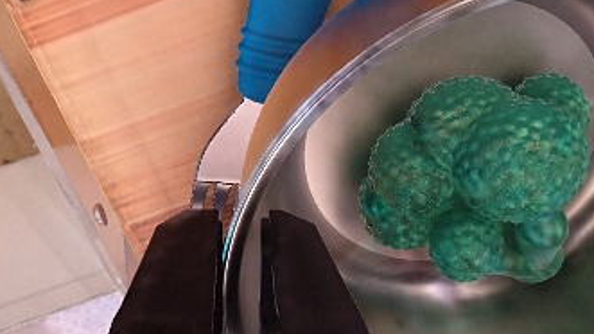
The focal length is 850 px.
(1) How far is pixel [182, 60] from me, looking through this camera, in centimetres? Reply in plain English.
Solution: Along the camera's viewing axis, pixel [182, 60] is 22.2cm out.
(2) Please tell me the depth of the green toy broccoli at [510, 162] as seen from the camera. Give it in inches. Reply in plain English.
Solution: The range from the camera to the green toy broccoli at [510, 162] is 6.6in.
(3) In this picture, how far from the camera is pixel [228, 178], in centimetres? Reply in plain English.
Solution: The z-distance from the camera to pixel [228, 178] is 24.2cm.
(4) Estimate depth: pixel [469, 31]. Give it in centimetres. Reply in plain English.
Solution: From the lens, pixel [469, 31] is about 18.6cm away.
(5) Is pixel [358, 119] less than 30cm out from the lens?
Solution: yes
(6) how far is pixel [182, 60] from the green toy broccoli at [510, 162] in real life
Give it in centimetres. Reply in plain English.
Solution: A straight line from the green toy broccoli at [510, 162] to pixel [182, 60] would be 9.4cm long.
